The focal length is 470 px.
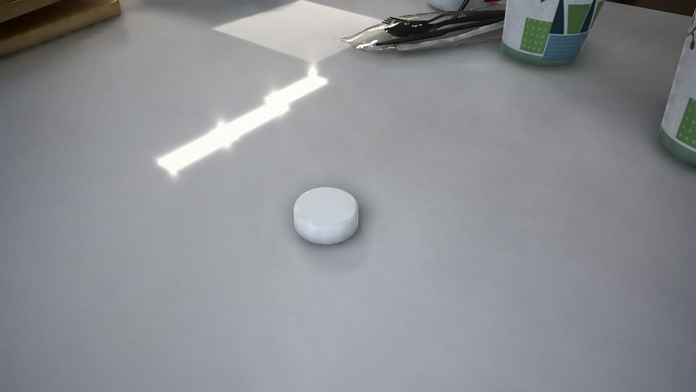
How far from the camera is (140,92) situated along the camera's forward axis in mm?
310

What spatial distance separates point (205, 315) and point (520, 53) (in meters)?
0.308

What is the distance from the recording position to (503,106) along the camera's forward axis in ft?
1.006

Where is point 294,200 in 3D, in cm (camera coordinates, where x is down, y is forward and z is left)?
(0.2, 22.4, 2.6)

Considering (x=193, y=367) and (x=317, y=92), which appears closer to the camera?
(x=193, y=367)

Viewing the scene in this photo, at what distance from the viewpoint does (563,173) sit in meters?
0.247

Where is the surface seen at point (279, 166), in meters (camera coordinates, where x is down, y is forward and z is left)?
(-0.016, 0.247, 0.037)

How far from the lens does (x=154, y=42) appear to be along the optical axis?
381mm

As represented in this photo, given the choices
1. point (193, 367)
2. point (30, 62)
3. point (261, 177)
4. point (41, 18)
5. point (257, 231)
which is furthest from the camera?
point (41, 18)

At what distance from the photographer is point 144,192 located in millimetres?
227

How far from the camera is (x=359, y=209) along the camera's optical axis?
0.722ft

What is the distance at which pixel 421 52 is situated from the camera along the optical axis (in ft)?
1.242

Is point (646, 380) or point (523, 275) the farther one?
point (523, 275)

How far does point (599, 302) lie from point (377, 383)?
0.309 feet

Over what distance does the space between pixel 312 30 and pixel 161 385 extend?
33.6cm

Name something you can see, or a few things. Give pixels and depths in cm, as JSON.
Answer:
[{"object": "white bottle cap", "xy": [338, 217], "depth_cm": 19.9}, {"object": "wrapped black cutlery", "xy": [424, 27], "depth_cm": 37.3}]

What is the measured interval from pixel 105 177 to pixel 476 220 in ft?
0.604

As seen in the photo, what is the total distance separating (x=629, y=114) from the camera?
30.2cm
